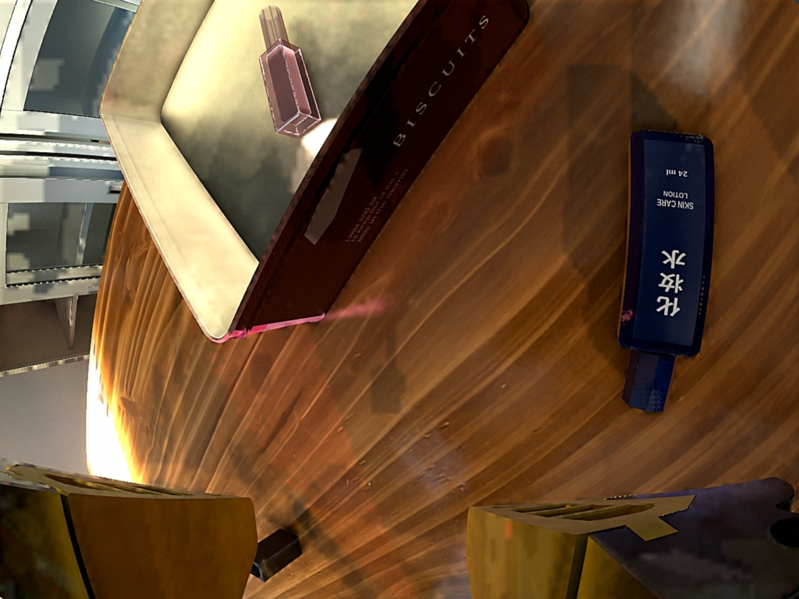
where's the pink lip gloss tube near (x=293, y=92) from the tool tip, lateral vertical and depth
left 0.040 metres; up 0.161 metres; forward 0.066 metres
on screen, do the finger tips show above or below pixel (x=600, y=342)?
below
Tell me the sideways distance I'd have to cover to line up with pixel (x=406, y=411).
right 0.013 metres
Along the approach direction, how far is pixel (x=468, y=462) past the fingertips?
0.081 metres
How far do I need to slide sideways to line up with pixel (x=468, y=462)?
right 0.039 metres
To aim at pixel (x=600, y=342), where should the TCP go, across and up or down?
right 0.082 metres; up 0.045 metres
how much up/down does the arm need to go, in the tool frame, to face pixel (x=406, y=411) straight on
up 0.015 metres
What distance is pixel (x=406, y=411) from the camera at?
0.173 metres
